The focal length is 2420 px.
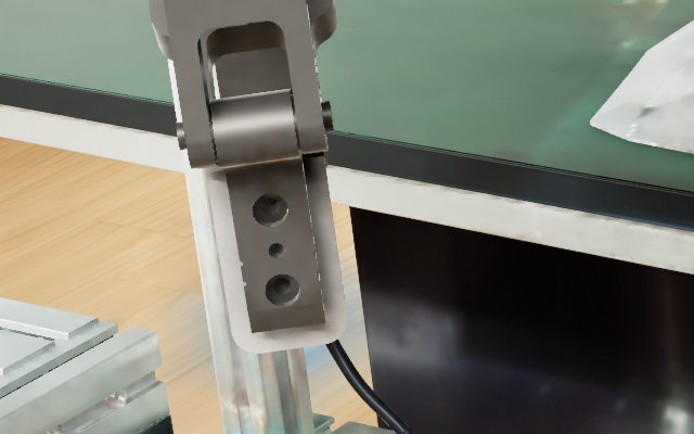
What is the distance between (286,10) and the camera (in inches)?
16.27

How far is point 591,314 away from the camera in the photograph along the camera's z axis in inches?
78.28

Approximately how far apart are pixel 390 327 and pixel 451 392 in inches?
3.12

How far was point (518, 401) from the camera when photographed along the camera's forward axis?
2073 millimetres

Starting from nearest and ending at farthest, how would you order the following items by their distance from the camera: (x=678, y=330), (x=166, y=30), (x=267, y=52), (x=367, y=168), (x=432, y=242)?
(x=166, y=30) < (x=267, y=52) < (x=367, y=168) < (x=678, y=330) < (x=432, y=242)

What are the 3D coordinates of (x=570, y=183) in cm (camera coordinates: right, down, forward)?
(13.6, -2.0, 147.6)

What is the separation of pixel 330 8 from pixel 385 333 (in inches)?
67.16

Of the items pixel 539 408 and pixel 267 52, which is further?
pixel 539 408

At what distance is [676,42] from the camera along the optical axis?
5.430 ft

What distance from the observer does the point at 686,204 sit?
1.420 meters

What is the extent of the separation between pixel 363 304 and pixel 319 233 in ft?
5.570

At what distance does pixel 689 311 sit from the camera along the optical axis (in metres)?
1.925

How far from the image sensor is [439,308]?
2092 millimetres

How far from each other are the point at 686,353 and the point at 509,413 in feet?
0.673

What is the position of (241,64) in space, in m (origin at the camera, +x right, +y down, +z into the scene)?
(-0.023, -0.034, 0.536)

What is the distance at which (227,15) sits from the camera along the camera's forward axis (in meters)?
0.413

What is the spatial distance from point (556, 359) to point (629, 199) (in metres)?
0.595

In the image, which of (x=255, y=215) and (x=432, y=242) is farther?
(x=432, y=242)

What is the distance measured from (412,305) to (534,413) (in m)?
0.144

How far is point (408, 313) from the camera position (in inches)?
83.37

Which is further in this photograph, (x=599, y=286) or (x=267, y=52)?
(x=599, y=286)

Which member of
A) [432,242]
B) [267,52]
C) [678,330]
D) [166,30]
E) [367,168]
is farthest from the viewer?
[432,242]

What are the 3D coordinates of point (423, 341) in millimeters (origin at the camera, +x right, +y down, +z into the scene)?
(67, 109, 2118)
